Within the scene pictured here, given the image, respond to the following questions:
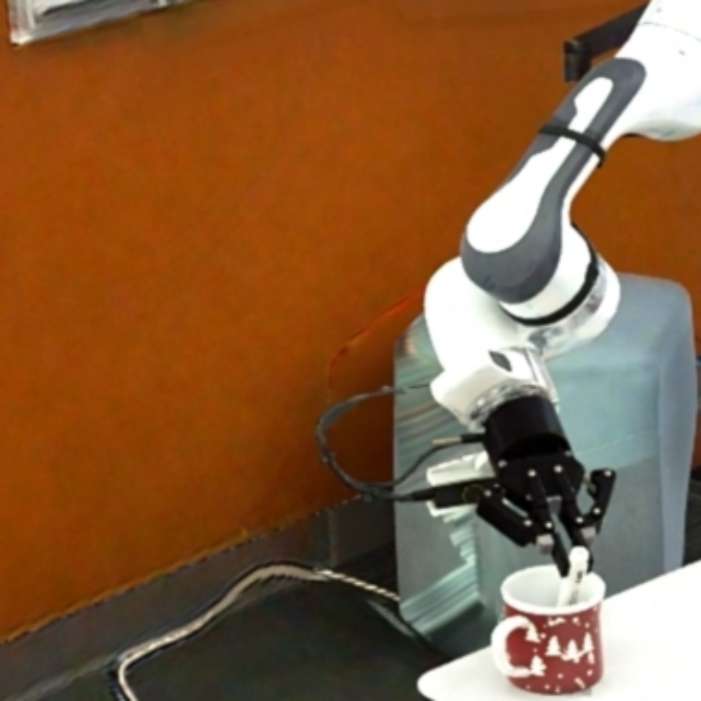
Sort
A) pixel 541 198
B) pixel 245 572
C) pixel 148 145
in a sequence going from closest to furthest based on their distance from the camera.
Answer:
pixel 541 198 < pixel 148 145 < pixel 245 572

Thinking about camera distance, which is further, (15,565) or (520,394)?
(15,565)

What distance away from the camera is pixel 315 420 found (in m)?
4.364

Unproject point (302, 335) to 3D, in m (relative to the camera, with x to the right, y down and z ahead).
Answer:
(-0.070, -0.021, 4.305)

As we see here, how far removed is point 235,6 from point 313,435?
2.204 feet

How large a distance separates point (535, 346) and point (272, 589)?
66.42 inches

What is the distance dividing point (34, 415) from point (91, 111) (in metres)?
0.413

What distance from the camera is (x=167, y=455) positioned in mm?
4178

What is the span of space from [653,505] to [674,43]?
1.316m

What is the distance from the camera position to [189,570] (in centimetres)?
425.3

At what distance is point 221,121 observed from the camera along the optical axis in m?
4.101

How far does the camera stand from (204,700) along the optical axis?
4069 mm

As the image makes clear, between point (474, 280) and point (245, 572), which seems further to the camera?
point (245, 572)

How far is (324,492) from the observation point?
14.477 feet

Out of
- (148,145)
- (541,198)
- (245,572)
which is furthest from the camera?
(245,572)

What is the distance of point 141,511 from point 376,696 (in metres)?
0.426

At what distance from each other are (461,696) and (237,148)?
62.95 inches

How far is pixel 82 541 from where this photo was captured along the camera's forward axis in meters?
4.105

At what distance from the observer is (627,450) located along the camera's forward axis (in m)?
3.949

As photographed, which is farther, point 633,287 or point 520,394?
point 633,287

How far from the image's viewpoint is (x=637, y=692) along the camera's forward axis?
2.662 metres

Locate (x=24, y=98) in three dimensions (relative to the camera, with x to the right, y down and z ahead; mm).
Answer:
(-420, -325, 3860)

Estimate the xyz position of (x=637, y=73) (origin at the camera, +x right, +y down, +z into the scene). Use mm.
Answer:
(263, -254, 2735)
